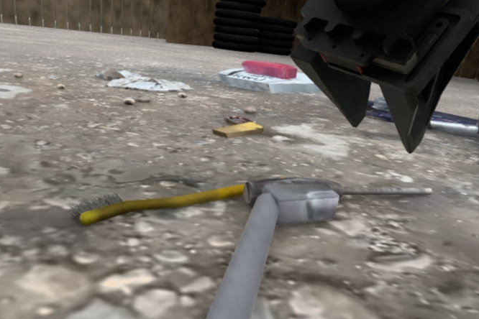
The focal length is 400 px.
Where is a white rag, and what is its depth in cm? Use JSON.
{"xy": [139, 83], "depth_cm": 109.7}
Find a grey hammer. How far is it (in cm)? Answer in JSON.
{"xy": [319, 203], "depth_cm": 38.2}
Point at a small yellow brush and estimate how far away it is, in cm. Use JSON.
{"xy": [119, 205], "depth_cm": 35.2}
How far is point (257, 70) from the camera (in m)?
1.430
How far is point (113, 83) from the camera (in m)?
1.063
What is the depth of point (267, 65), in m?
1.395
